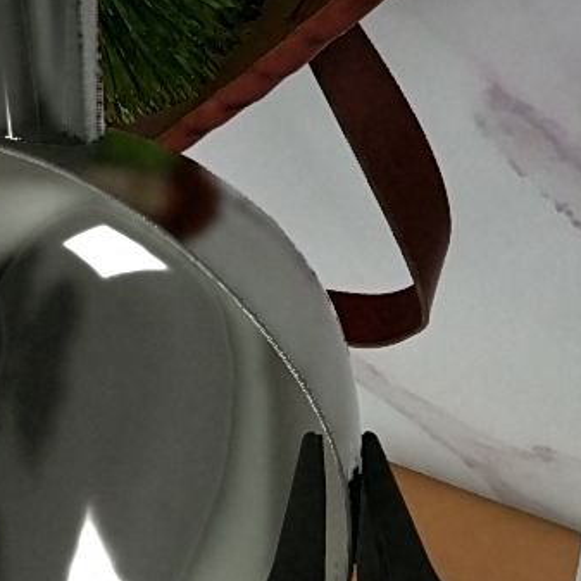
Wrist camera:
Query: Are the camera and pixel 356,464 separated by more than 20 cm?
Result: No.
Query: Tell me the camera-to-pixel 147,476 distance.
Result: 18 cm.
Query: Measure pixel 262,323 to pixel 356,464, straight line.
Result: 3 cm.
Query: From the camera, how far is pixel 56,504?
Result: 18 cm.
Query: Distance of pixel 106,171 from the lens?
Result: 9 cm.
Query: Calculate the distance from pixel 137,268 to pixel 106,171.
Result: 7 cm.
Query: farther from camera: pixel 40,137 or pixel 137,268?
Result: Pixel 137,268.
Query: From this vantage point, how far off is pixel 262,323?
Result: 9 cm.
